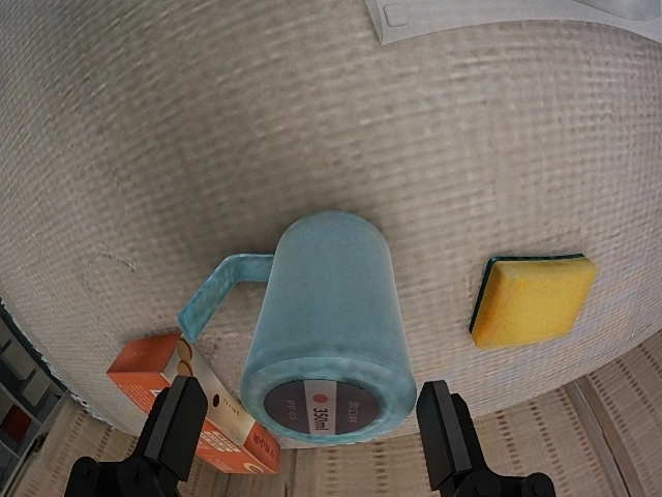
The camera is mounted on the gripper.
Q: What distance separates the yellow sponge located at 559,290 from the camera? I need it in mm.
A: 167 mm
Q: Tell me the distance from the viewpoint to point 575,262. I need it in mm.
A: 172 mm
Q: How far from point 169,424 is the yellow sponge located at 559,290? I need it in mm.
A: 238 mm
